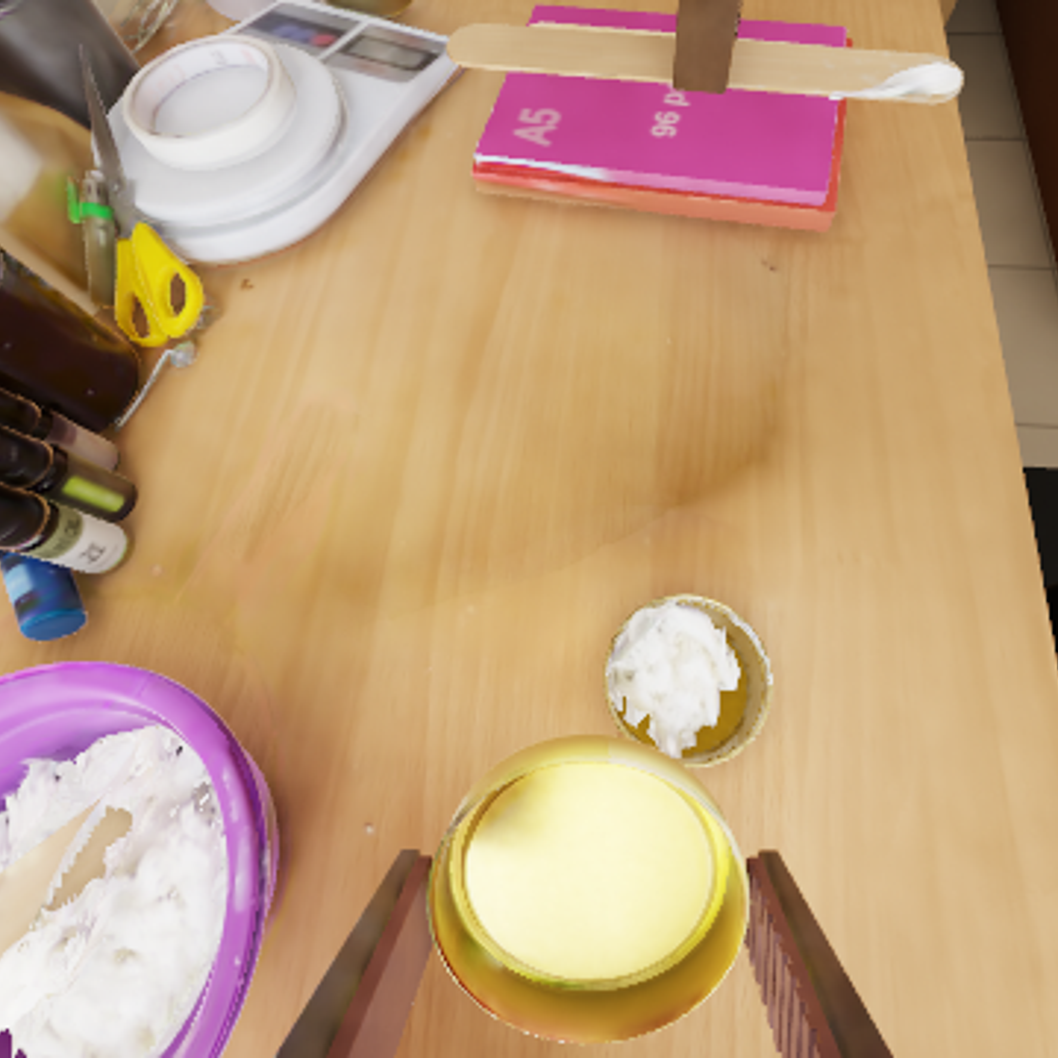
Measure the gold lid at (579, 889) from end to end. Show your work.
True size: about 6.7 cm
Edges: (429, 889), (749, 889)
Apparent size = 749 - 429 = 320 px
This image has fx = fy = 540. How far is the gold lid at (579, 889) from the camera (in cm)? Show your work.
Depth = focal length * true size / apparent size = 540 * 6.7 / 320 = 11.3 cm
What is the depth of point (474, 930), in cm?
12.2
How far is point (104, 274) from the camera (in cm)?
31.1
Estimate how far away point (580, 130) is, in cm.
32.4
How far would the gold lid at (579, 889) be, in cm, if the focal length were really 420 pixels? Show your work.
Depth = focal length * true size / apparent size = 420 * 6.7 / 320 = 8.8 cm
